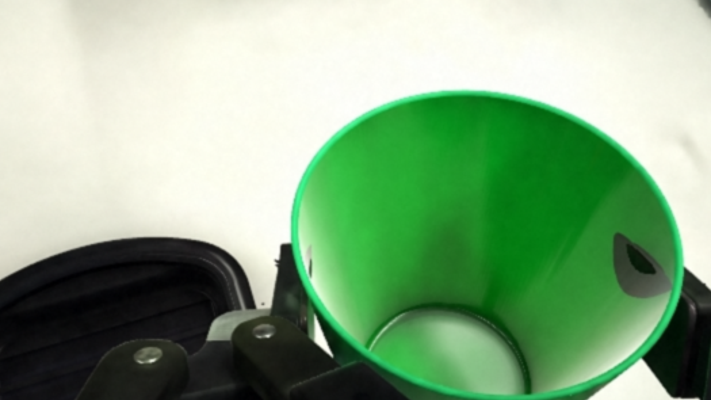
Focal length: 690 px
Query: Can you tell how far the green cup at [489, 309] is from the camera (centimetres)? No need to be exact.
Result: Approximately 21 centimetres
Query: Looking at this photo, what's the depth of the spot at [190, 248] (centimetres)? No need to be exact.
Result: Approximately 35 centimetres
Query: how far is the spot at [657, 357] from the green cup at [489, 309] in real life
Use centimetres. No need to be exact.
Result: Approximately 7 centimetres
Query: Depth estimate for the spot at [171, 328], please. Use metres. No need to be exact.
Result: Approximately 0.36 metres
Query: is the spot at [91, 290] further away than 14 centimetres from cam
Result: Yes
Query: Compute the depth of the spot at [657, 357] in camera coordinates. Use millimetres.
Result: Approximately 140 millimetres
